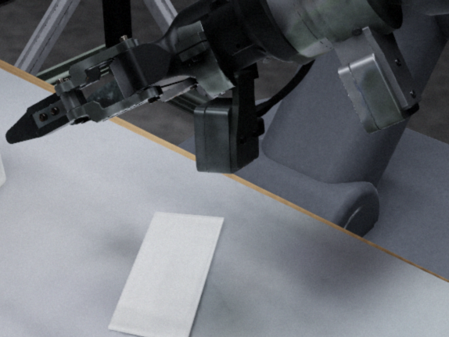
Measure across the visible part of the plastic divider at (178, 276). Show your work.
Actual span ≈ 5.4 cm
Edge pixels: (133, 263), (203, 284)
Apparent span = √((203 − 133)² + (284 − 263)²) = 73 px
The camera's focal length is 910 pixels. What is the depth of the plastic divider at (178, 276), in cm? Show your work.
Depth = focal length × actual span / apparent span = 910 × 5.4 / 73 = 67.3 cm
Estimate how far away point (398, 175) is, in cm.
140.2
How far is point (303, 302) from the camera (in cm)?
62.5
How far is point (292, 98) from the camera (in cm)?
128.5
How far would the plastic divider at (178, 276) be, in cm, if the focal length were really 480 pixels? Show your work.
Depth = focal length × actual span / apparent span = 480 × 5.4 / 73 = 35.5 cm
